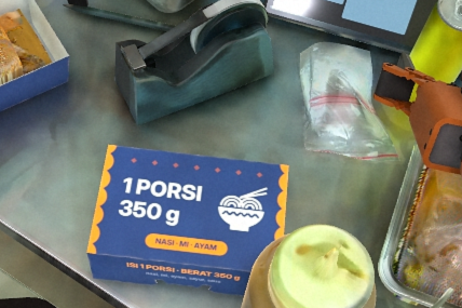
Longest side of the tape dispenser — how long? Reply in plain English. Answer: In the real world, the longest dimension of the tape dispenser is about 0.161 metres.
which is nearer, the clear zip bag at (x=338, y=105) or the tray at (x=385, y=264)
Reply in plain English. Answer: Of the clear zip bag at (x=338, y=105) and the tray at (x=385, y=264), the one in front from the camera's view is the tray.
